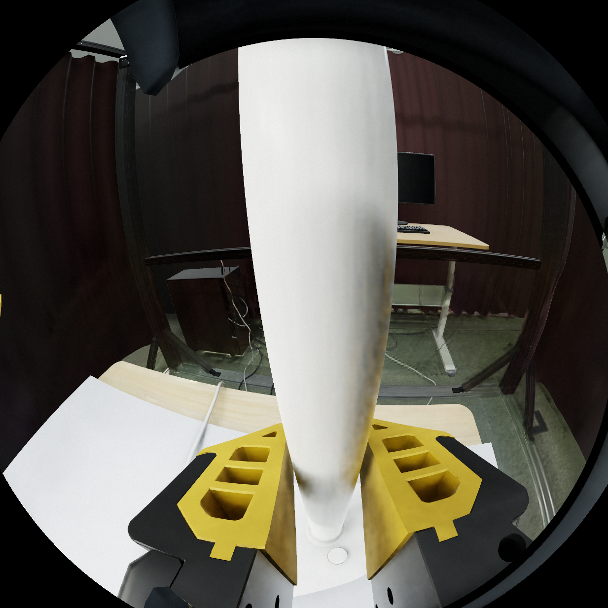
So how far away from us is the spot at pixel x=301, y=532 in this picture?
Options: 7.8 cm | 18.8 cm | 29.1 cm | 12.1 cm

12.1 cm

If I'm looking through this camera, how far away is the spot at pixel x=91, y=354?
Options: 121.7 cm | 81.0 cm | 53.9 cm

81.0 cm

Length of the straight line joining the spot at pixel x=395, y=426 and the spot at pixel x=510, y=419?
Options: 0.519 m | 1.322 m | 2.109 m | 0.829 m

1.322 m

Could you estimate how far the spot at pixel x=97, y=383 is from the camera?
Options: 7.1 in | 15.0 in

15.0 in

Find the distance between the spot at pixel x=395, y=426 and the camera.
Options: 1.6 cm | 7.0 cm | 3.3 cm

7.0 cm

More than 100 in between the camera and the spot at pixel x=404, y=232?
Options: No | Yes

No

